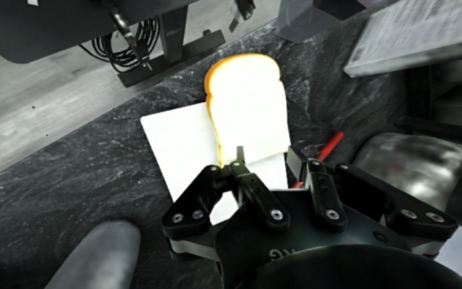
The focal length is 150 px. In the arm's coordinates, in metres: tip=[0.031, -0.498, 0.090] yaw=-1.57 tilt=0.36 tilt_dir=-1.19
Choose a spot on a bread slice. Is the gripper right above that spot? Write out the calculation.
Bread slice: at (248, 113)
Going straight down, the gripper lands at: (251, 145)
Error right in the picture ≈ -0.005 m
Error up in the picture ≈ 0.042 m
Picture right, in the arm's axes = (cos(yaw), sin(yaw)) = (cos(-1.57), sin(-1.57)) = (0.001, -1.000)
Picture up, in the arm's axes = (-sin(yaw), cos(yaw)) = (1.000, 0.001)
Move = error right × picture right + error up × picture up = -0.005 × (0.001, -1.000) + 0.042 × (1.000, 0.001) = (0.042, 0.005) m
Target = tip + move = (0.031, -0.498) + (0.042, 0.005) = (0.073, -0.493) m
Length of the move = √(0.042² + 0.005²) = 0.042 m
Lined up (within 0.02 m)? 0.042 ≥ 0.02, so no
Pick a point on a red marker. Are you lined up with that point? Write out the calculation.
Red marker: at (325, 149)
Going straight down, the gripper lands at: (251, 145)
Error right in the picture ≈ 0.165 m
Error up in the picture ≈ -0.034 m
Picture right, in the arm's axes = (cos(yaw), sin(yaw)) = (cos(-1.57), sin(-1.57)) = (0.001, -1.000)
Picture up, in the arm's axes = (-sin(yaw), cos(yaw)) = (1.000, 0.001)
Move = error right × picture right + error up × picture up = 0.165 × (0.001, -1.000) + (-0.034) × (1.000, 0.001) = (-0.034, -0.165) m
Target = tip + move = (0.031, -0.498) + (-0.034, -0.165) = (-0.003, -0.663) m
Length of the move = √((-0.034)² + (-0.165)²) = 0.168 m
Lined up (within 0.02 m)? 0.168 ≥ 0.02, so no
